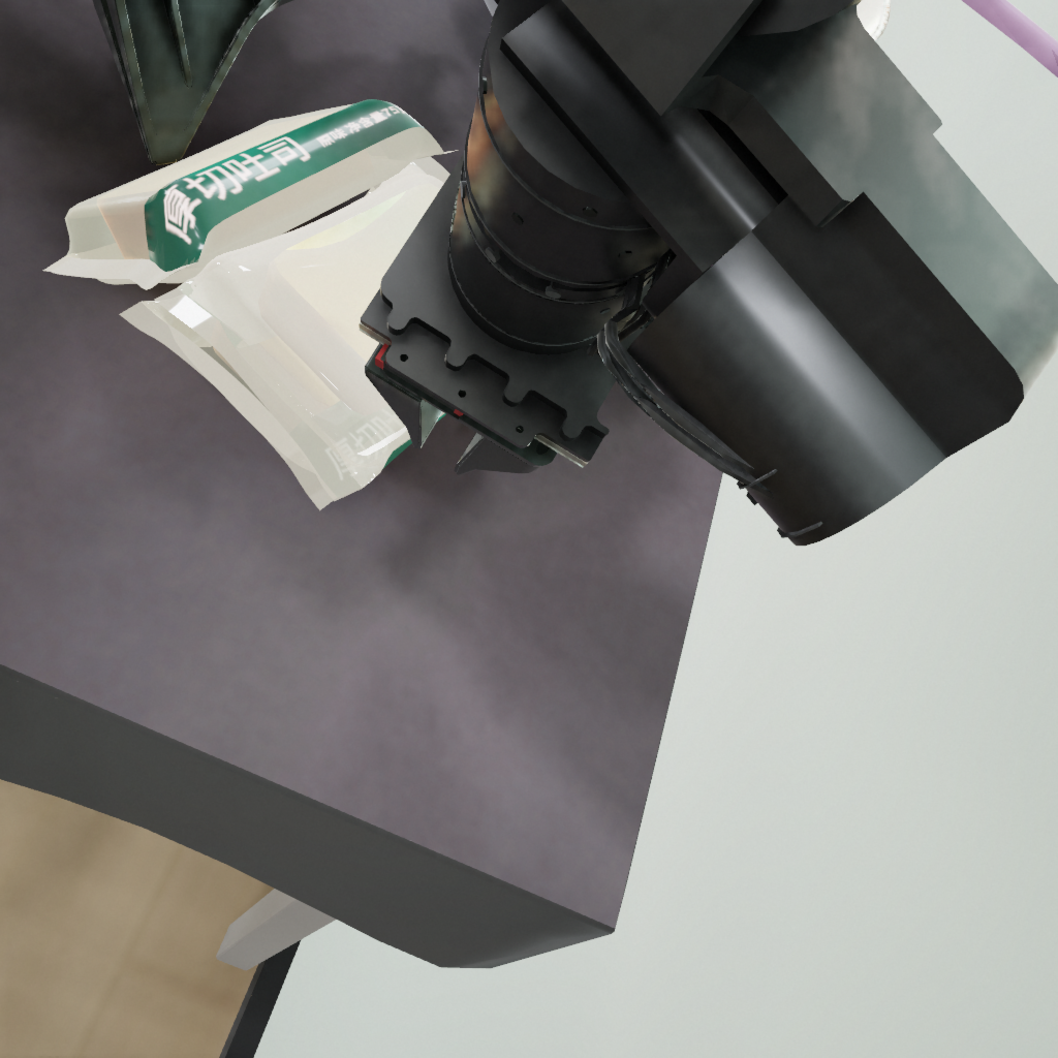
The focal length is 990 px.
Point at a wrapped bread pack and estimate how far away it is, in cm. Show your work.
Position in the image: (370, 150)
Edges: (58, 273), (414, 119)
Span in the image = sqrt((414 - 58)^2 + (273 - 119)^2) = 388 px
True span: about 16.1 cm
Distance = focal length * true span / span in the image = 990 * 16.1 / 388 = 41.1 cm
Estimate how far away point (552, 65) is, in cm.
18.9
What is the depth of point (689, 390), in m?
0.209
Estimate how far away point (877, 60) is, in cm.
19.7
